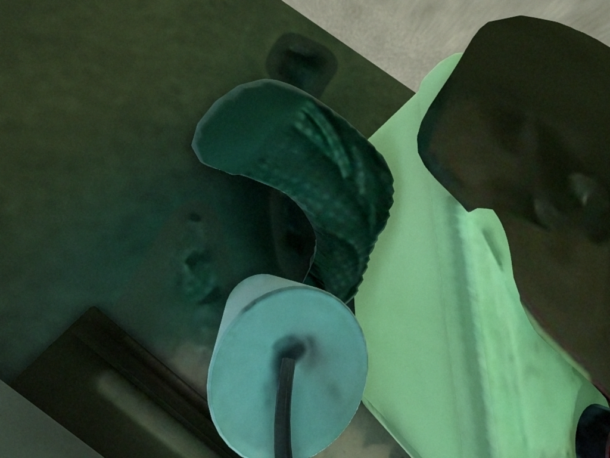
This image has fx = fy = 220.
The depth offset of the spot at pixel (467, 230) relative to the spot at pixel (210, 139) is -0.043 meters.
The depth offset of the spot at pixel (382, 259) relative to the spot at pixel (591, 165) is 0.054 meters.
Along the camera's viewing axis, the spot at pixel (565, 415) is 0.081 meters out.
